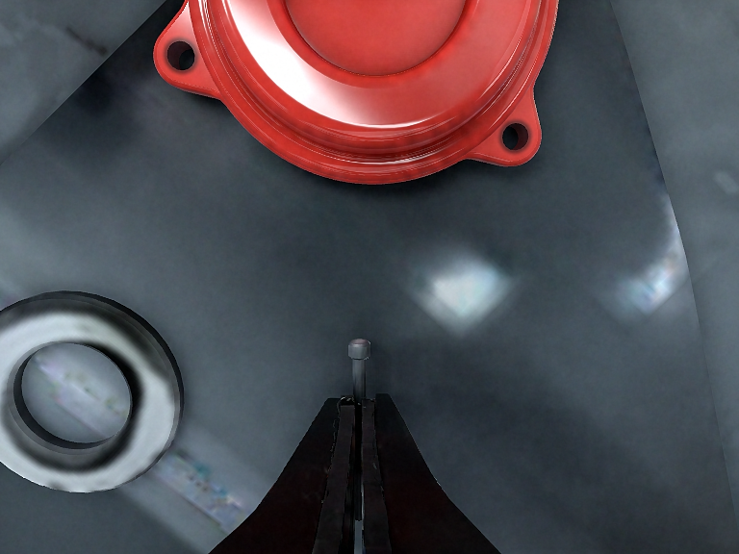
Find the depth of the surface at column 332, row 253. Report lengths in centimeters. It's about 9.9 cm away.
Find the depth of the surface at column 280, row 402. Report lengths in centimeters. It's about 10.5 cm away.
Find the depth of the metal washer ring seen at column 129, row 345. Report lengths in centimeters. It's about 9.8 cm away.
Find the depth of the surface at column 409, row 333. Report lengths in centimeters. It's about 10.3 cm away.
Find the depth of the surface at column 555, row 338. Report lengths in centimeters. It's about 10.4 cm away.
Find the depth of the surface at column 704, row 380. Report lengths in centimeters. It's about 10.7 cm away.
